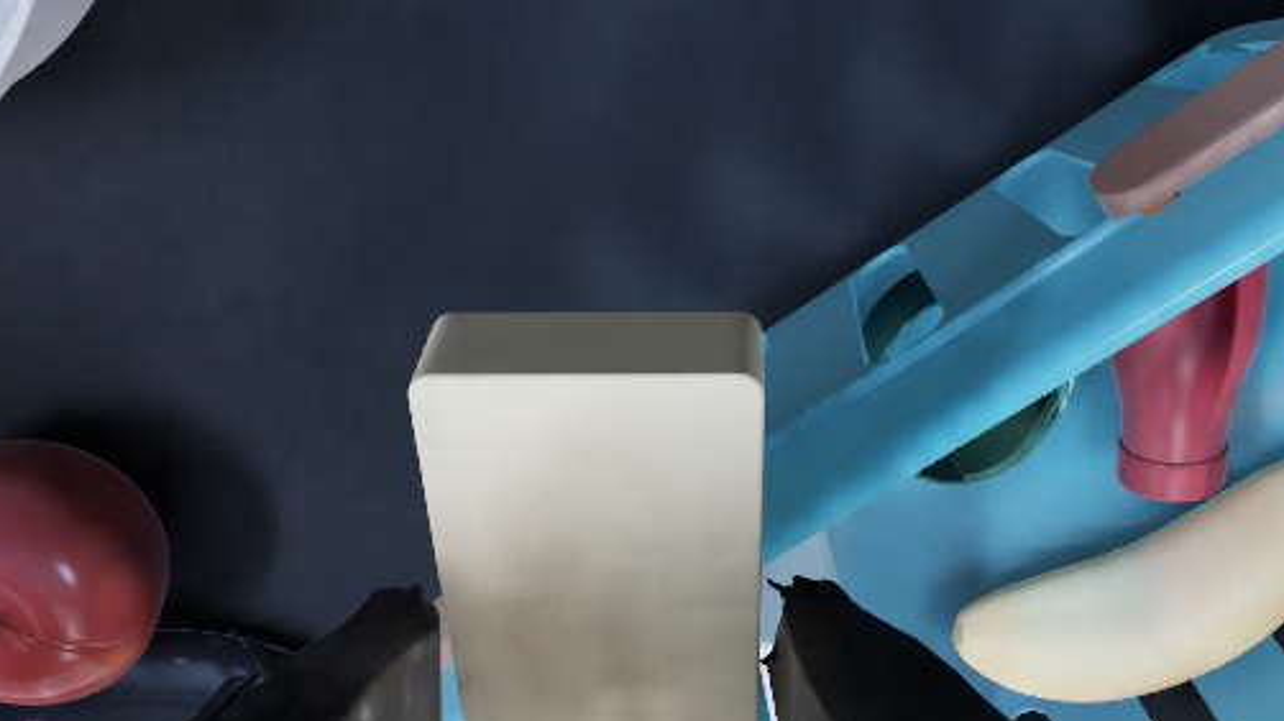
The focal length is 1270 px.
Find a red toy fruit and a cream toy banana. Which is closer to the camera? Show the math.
Red toy fruit: at (52, 568), depth: about 24.2 cm
Cream toy banana: at (1047, 632), depth: about 27.0 cm
Depths: 24.2 < 27.0
Closer: red toy fruit
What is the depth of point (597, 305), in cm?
26.3
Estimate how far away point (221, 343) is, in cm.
26.5
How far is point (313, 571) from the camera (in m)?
0.291
